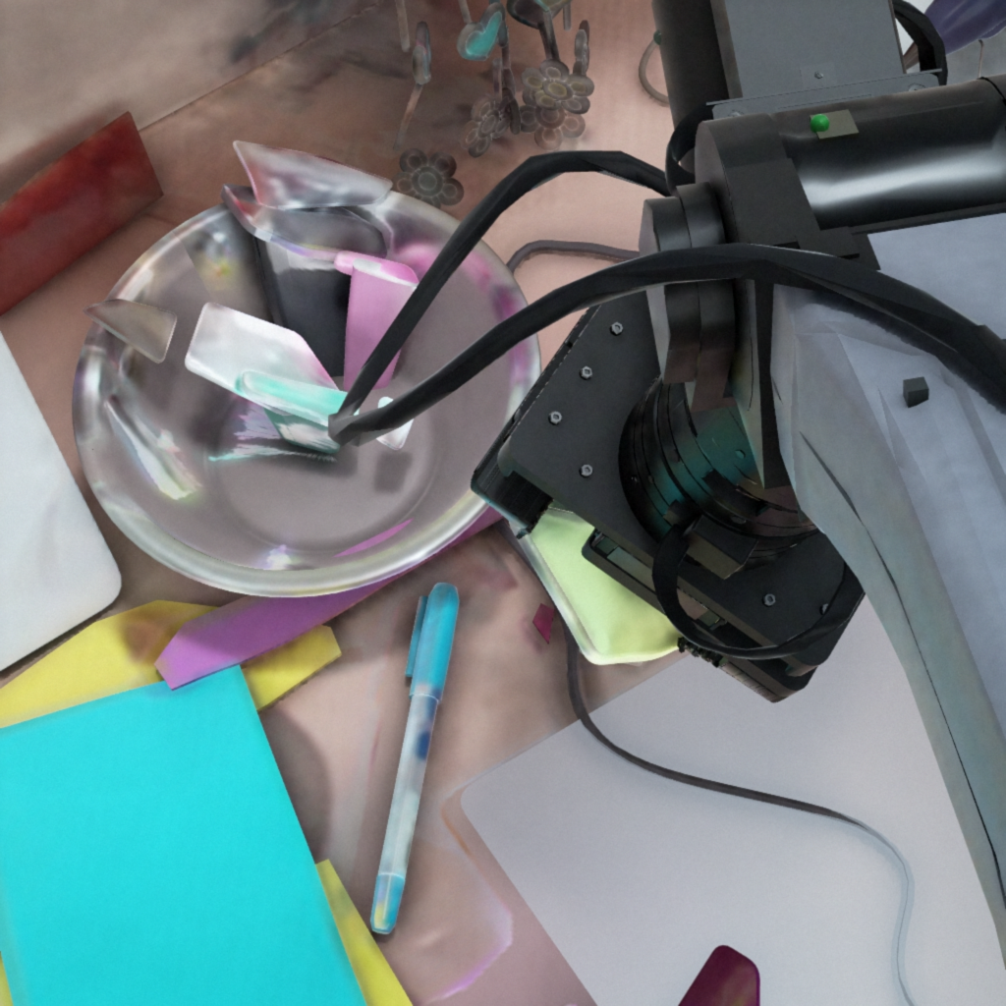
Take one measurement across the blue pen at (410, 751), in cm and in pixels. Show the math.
True size: about 12.8 cm
Opposite edges: (375, 932), (443, 582)
Size in the image = sqrt((443 - 375)^2 + (932 - 582)^2) = 357 px
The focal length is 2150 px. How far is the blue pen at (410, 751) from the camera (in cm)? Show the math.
Depth = focal length * true size / size in the image = 2150 * 12.8 / 357 = 77.1 cm
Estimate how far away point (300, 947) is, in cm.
70.8
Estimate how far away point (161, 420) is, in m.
0.796
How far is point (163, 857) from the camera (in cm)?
72.6
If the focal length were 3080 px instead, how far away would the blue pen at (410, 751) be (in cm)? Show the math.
Depth = focal length * true size / size in the image = 3080 * 12.8 / 357 = 110.4 cm
